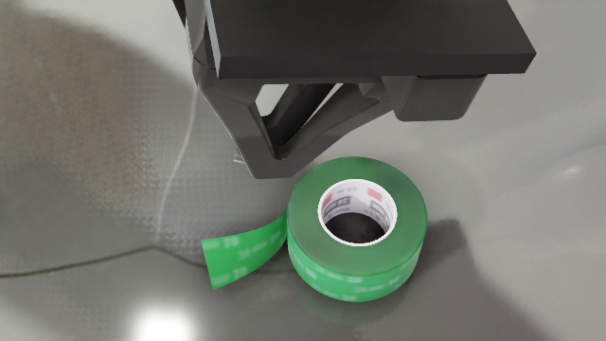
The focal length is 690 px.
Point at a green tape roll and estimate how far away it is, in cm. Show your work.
Position in the image: (328, 260)
Edge pixels: (309, 285), (320, 164)
Size in pixels = √((320 − 309)² + (285 − 164)²) = 121 px
Real size ≈ 4.8 cm
Distance = focal length × real size / size in pixels = 690 × 4.8 / 121 = 27.4 cm
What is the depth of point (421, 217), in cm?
26.2
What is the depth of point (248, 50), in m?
0.125
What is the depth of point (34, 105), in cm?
32.2
